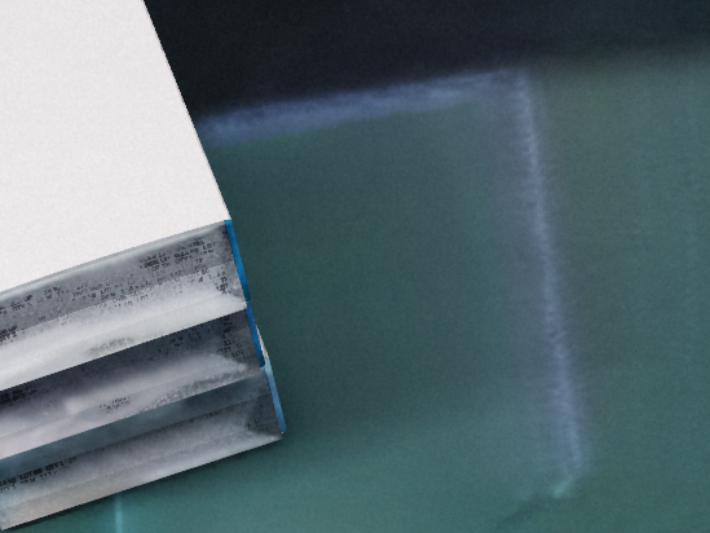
Question: Distance from camera to the surface at (154,3): does it exceed 0.84 m?
Answer: Yes

Question: So how far away from us is the surface at (58,272) in this picture in m? Leave out the unit.
Answer: 1.32

Question: Give an estimate of the distance between the surface at (236,21) and the surface at (356,220). [m] Leave out the unit.
Answer: 0.12

Question: Distance of the surface at (356,220) from the lens in m? Leave out the unit.
Answer: 1.49

